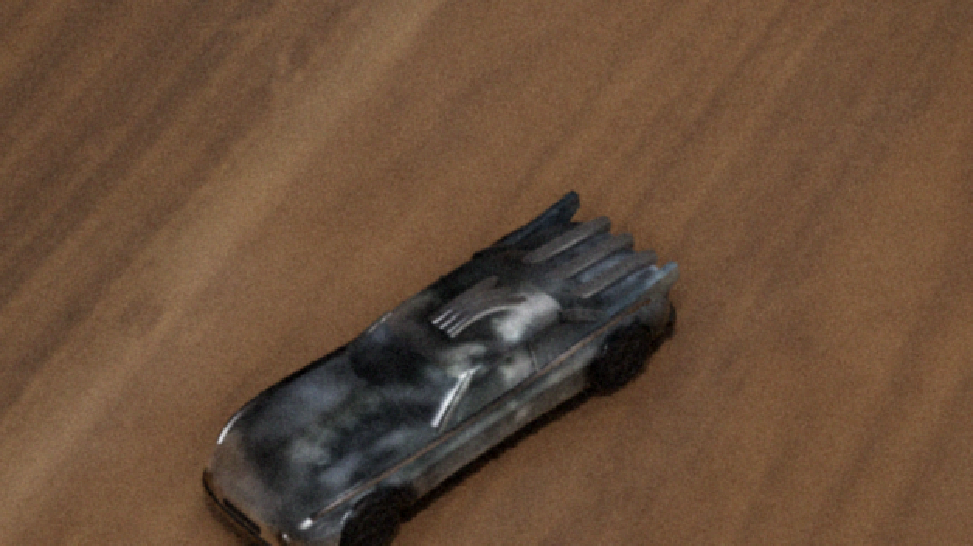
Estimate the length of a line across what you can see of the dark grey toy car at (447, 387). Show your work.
Physical span ≈ 2.4 cm
Edge pixels: (394, 308), (488, 449)
Span in pixels = sqrt((488 - 394)^2 + (449 - 308)^2) = 169 px
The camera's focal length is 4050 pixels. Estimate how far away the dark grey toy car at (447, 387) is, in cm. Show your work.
Distance from the camera = focal length * physical span / span in pixels = 4050 * 2.4 / 169 = 57.5 cm
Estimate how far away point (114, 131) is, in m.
0.64
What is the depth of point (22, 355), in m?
0.60
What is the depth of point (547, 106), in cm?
63.6
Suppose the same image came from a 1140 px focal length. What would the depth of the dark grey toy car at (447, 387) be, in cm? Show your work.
Distance from the camera = focal length * physical span / span in pixels = 1140 * 2.4 / 169 = 16.2 cm
